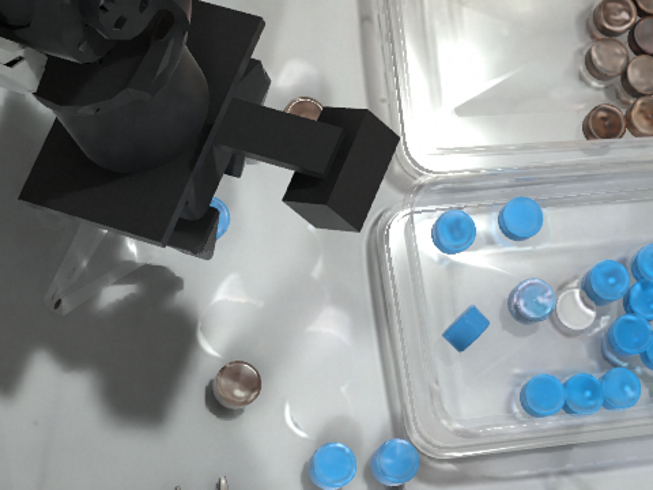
<question>I need the actual distance from the brown chocolate at (644, 37) to the short blue cylinder at (644, 300), not the on-screen one. (Unit: inches) No need to be exact. Answer in a sentence.</question>
<answer>As the crow flies, the brown chocolate at (644, 37) to the short blue cylinder at (644, 300) is 5 inches.</answer>
<question>I need the actual distance from the surface at (294, 394) to the surface at (166, 242), not the on-screen one. (Unit: inches) No need to be exact. Answer in a sentence.</question>
<answer>As the crow flies, the surface at (294, 394) to the surface at (166, 242) is 6 inches.</answer>
<question>I need the actual distance from the surface at (150, 102) to the surface at (124, 26), not the on-screen one. (Unit: inches) No need to be exact. Answer in a sentence.</question>
<answer>As the crow flies, the surface at (150, 102) to the surface at (124, 26) is 3 inches.</answer>
<question>I need the actual distance from the surface at (319, 448) to the surface at (197, 123), not the on-screen one. (Unit: inches) No need to be exact. Answer in a sentence.</question>
<answer>As the crow flies, the surface at (319, 448) to the surface at (197, 123) is 7 inches.</answer>
